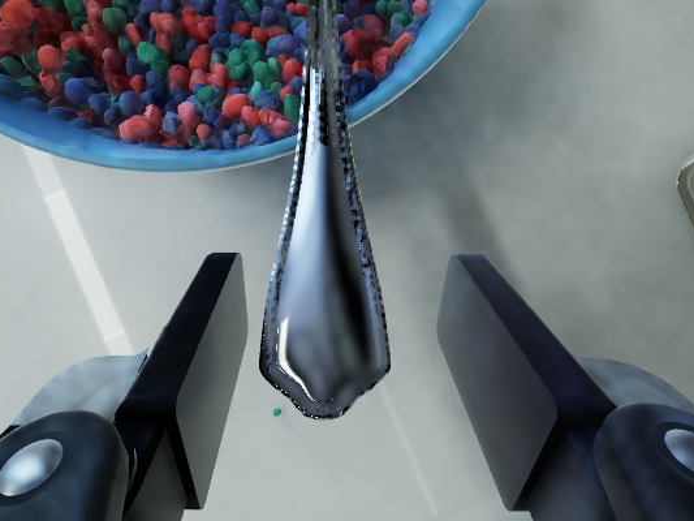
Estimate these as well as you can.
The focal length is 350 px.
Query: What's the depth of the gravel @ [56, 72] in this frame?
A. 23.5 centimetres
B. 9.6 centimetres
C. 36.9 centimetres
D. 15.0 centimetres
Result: B.
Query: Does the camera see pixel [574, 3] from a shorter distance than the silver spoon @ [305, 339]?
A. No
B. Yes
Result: A.
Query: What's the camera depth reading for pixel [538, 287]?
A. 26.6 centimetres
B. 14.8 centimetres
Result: B.
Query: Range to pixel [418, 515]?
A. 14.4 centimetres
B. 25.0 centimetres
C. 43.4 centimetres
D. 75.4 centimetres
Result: A.
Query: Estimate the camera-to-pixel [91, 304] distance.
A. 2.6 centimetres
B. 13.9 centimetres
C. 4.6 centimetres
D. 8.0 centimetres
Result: B.
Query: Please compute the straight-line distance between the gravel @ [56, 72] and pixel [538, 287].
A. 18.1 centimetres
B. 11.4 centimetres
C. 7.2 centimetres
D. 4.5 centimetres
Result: A.
